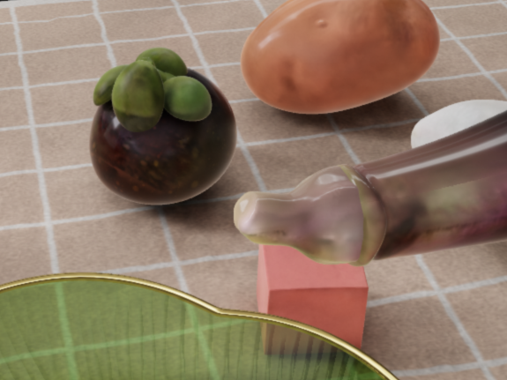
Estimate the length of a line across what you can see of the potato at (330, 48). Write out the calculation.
Real size: about 9.3 cm
Edges: (241, 70), (437, 22)
Size in pixels = sqrt((437 - 241)^2 + (70 - 22)^2) = 202 px
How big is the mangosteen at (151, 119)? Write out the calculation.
Real size: about 6.2 cm
Edges: (122, 64), (193, 196)
Size in pixels = sqrt((193 - 122)^2 + (196 - 64)^2) = 150 px
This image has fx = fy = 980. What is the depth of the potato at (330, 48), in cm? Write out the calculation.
Distance = focal length * real size / size in pixels = 980 * 9.3 / 202 = 45.1 cm
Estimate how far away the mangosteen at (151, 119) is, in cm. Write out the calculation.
Distance = focal length * real size / size in pixels = 980 * 6.2 / 150 = 40.5 cm
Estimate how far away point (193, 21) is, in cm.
56.8
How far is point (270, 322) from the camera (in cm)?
31.1
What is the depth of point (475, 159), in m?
0.26
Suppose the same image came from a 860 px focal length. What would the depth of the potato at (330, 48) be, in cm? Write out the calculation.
Distance = focal length * real size / size in pixels = 860 * 9.3 / 202 = 39.6 cm
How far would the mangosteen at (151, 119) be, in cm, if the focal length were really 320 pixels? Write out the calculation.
Distance = focal length * real size / size in pixels = 320 * 6.2 / 150 = 13.2 cm
